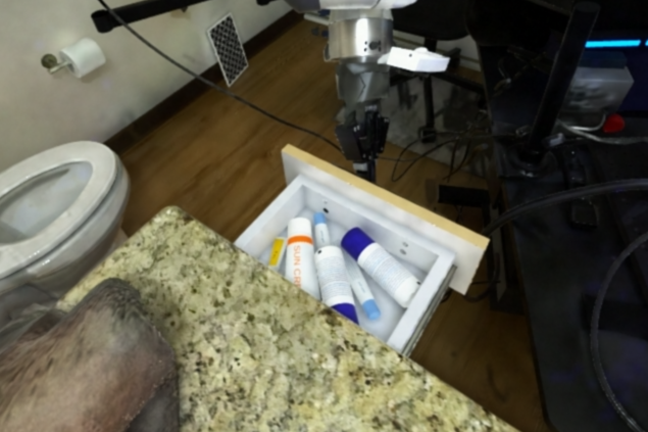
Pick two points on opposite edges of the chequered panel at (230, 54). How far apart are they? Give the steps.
Actual size ≈ 27.3 cm
Edge pixels: (218, 21), (238, 75)
Size in the image = √((238 - 218)² + (75 - 21)²) = 58 px
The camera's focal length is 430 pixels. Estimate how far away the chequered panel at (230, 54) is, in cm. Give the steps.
Distance = focal length × actual size / size in the image = 430 × 27.3 / 58 = 202.4 cm
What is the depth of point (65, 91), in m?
1.522
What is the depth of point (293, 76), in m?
2.110
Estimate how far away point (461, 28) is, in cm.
148.8
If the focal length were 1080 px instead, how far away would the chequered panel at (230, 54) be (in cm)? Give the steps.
Distance = focal length × actual size / size in the image = 1080 × 27.3 / 58 = 508.3 cm
